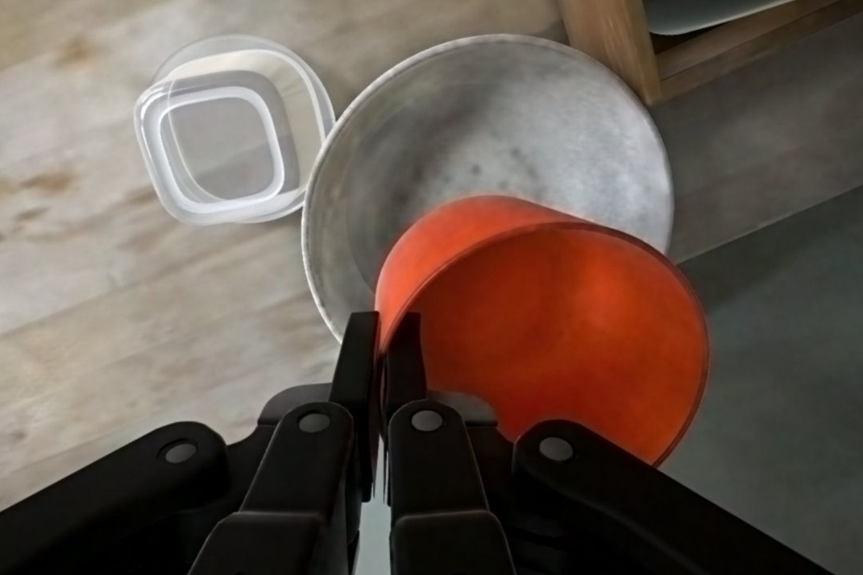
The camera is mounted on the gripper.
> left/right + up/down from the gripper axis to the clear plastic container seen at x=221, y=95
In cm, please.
It's 5.2 centimeters to the left and 5.7 centimeters up.
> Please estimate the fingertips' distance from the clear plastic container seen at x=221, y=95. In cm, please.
Close to 9.6 centimeters.
